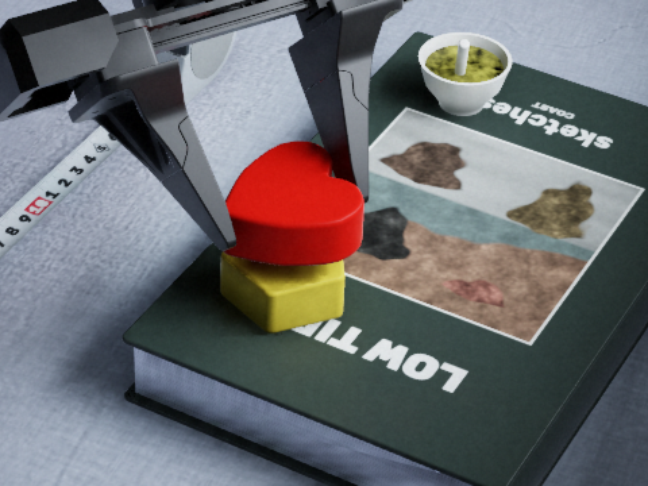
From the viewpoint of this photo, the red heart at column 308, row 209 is 79.4cm away.
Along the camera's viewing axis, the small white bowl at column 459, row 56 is 91.4cm out.
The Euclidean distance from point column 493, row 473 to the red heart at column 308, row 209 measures 12.0cm.
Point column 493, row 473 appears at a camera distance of 76.5cm.
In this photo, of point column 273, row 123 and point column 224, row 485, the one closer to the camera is point column 224, row 485.
